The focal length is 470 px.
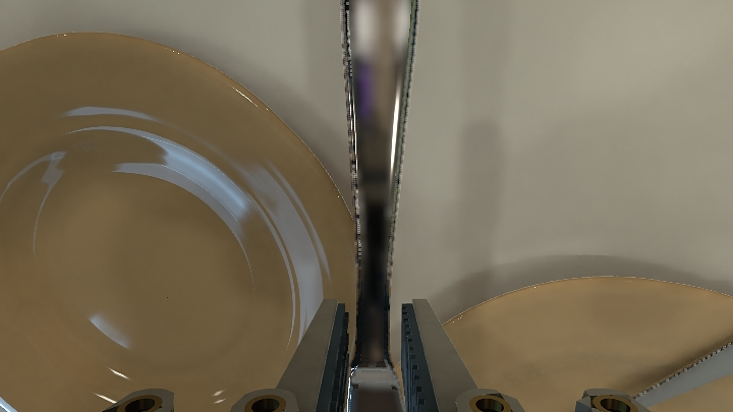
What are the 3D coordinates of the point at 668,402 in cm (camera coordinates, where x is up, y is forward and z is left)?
(-8.9, 21.1, -13.7)

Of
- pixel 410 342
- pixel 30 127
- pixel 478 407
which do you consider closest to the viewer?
pixel 478 407

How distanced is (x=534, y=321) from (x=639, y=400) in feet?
0.196

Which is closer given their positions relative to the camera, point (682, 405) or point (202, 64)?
point (202, 64)

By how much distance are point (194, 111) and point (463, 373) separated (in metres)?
0.148

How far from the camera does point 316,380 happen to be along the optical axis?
87 mm

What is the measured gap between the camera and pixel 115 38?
180mm

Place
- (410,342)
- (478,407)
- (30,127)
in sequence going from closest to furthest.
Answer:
(478,407) < (410,342) < (30,127)

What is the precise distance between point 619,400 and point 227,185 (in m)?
0.169

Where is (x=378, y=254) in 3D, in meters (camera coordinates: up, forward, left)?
(-0.013, 0.122, -0.003)

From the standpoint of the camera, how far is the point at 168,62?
0.179 metres

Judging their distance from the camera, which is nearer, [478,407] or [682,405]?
[478,407]

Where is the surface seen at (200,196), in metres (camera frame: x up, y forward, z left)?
(0.004, 0.214, 0.075)

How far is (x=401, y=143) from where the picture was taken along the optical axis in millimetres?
116

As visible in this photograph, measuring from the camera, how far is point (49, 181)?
220 millimetres

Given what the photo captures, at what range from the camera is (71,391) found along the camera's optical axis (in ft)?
0.826

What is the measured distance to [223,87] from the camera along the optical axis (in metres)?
0.179

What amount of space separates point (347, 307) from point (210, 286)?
2.88 inches

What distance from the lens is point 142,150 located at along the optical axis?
206 millimetres

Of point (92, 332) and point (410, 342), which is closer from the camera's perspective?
point (410, 342)

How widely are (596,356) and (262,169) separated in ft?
0.533

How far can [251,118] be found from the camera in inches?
7.16

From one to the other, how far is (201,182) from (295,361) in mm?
136
